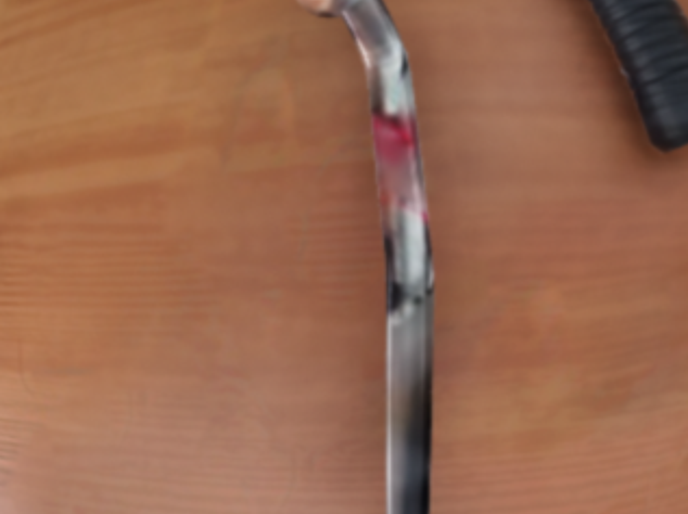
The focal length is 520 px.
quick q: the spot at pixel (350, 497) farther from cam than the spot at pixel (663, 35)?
Yes
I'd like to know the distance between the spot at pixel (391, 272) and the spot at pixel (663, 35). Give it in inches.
~4.3 in
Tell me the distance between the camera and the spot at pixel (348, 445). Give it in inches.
~6.3 in
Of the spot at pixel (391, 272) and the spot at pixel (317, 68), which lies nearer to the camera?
The spot at pixel (391, 272)
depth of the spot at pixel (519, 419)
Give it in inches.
~6.1 in
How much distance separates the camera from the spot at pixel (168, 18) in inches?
~6.5 in
